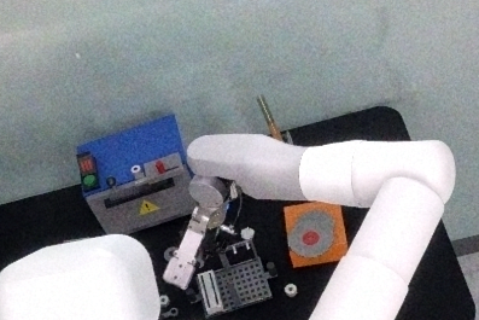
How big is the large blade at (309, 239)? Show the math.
Physical size ≈ 9.0 cm
Edges: (288, 239), (334, 239)
Size in pixels = 334 − 288 = 46 px
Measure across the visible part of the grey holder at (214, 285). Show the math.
Physical size ≈ 18.7 cm
Edges: (185, 293), (273, 264)
Size in pixels = √((273 − 185)² + (293 − 264)²) = 93 px
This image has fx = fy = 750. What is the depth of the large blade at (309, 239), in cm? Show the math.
Distance from the camera = focal length × physical size ÷ size in pixels = 750 × 9.0 ÷ 46 = 146.7 cm
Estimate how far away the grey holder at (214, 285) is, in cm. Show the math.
Distance from the camera = focal length × physical size ÷ size in pixels = 750 × 18.7 ÷ 93 = 150.8 cm
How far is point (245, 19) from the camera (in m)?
1.522
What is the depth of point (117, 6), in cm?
146.3
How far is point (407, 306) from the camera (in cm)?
143.0
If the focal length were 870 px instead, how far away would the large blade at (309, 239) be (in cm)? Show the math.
Distance from the camera = focal length × physical size ÷ size in pixels = 870 × 9.0 ÷ 46 = 170.2 cm
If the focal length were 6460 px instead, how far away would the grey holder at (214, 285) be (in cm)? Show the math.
Distance from the camera = focal length × physical size ÷ size in pixels = 6460 × 18.7 ÷ 93 = 1298.9 cm
